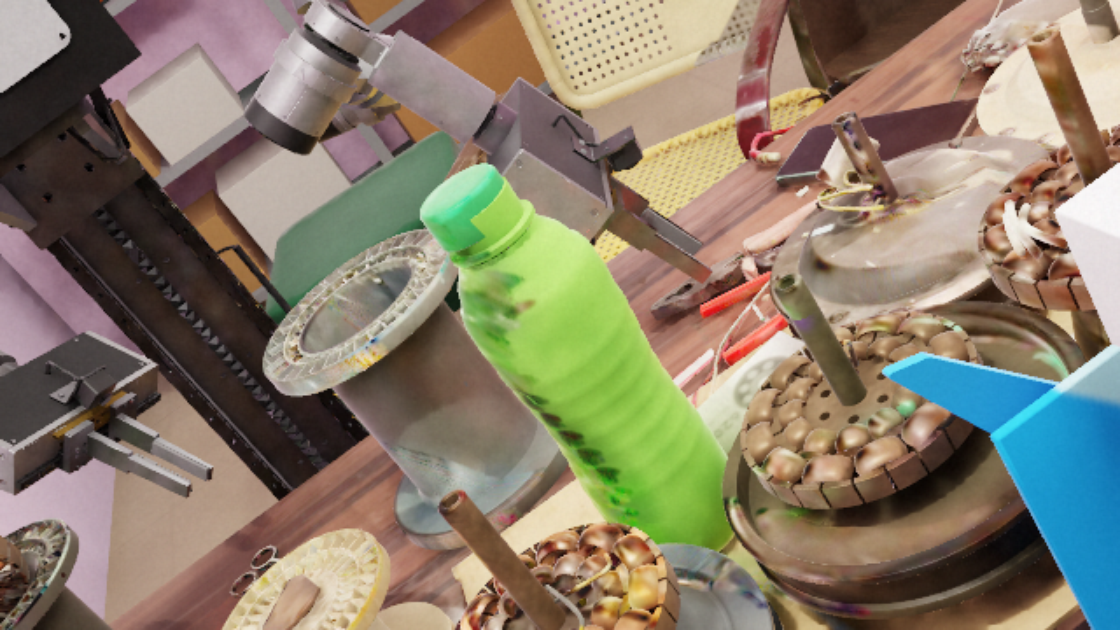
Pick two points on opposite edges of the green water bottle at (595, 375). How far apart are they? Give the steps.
Actual size ≈ 7.5 cm
Edges: (536, 418), (647, 338)
Size in pixels = √((647 - 536)² + (418 - 338)²) = 137 px
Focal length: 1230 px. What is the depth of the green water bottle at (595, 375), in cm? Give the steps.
Distance from the camera = focal length · actual size / size in pixels = 1230 · 7.5 / 137 = 67.3 cm
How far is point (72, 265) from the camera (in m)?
1.381
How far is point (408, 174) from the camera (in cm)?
263.9
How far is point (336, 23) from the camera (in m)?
0.825
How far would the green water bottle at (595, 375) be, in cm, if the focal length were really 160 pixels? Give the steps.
Distance from the camera = focal length · actual size / size in pixels = 160 · 7.5 / 137 = 8.8 cm
